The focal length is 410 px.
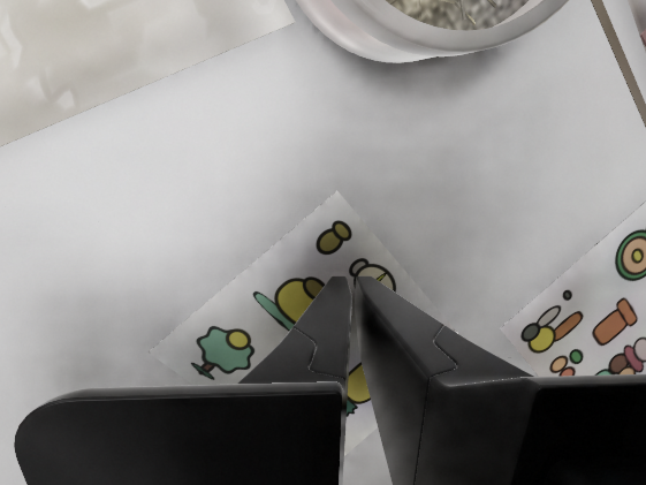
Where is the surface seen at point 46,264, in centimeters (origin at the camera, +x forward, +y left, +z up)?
(10.2, 6.8, -0.5)

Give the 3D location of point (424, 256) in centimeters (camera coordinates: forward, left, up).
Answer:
(12.4, -3.1, -0.4)

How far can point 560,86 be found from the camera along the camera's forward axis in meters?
0.116

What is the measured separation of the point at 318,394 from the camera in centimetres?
3.5

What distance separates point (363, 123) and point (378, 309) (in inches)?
1.98

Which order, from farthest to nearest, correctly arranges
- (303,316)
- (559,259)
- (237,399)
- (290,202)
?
(559,259)
(290,202)
(303,316)
(237,399)

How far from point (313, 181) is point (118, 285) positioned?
2.28 inches

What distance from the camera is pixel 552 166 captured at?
123 mm

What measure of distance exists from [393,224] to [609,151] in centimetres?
7.3

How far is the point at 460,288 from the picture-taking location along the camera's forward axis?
13.0cm

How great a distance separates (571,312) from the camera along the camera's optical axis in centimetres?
14.0

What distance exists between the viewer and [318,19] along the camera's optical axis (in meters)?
0.090

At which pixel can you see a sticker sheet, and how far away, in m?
[639,288], 0.143 m

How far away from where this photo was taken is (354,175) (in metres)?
0.111

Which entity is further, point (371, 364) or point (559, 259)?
point (559, 259)

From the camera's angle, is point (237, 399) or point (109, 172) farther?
point (109, 172)

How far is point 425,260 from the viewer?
0.408ft

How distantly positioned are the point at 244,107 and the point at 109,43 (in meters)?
0.030
